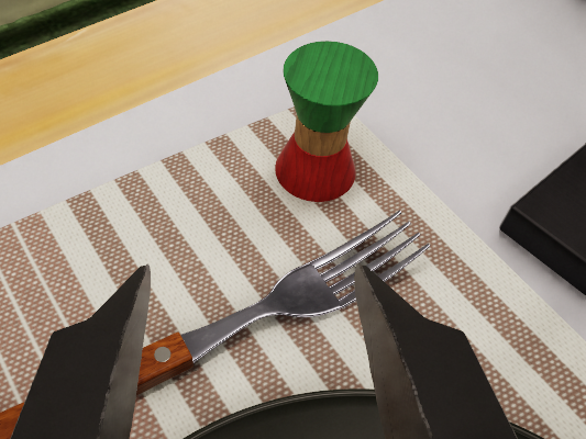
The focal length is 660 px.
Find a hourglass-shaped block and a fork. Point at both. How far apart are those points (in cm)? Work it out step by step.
Hourglass-shaped block: pixel (344, 70), depth: about 24.9 cm
Fork: pixel (156, 369), depth: about 22.8 cm
Gap in the image plane: about 12.7 cm
Depth gap = 24.9 - 22.8 = 2.1 cm
Distance = sqrt(gap in the image plane^2 + depth gap^2) = sqrt(12.7^2 + 2.1^2) = 12.9 cm
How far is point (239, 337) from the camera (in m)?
0.247
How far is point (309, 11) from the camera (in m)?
0.400
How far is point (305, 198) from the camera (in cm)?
28.4
